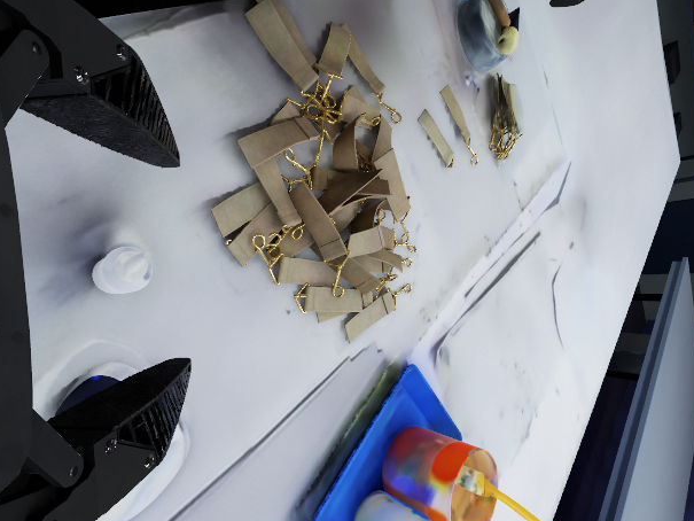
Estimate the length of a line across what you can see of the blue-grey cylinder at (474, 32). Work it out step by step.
Actual span ≈ 9.2 cm
Edges: (458, 41), (498, 21)
Span in the image = √((498 - 458)² + (41 - 21)²) = 45 px
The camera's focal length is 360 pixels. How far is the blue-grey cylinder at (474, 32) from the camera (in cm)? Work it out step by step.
Depth = focal length · actual span / span in the image = 360 · 9.2 / 45 = 73.6 cm
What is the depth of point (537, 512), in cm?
90.6
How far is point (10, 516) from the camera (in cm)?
8.6
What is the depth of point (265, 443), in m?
0.453
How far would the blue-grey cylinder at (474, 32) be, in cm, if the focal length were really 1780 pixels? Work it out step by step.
Depth = focal length · actual span / span in the image = 1780 · 9.2 / 45 = 363.9 cm
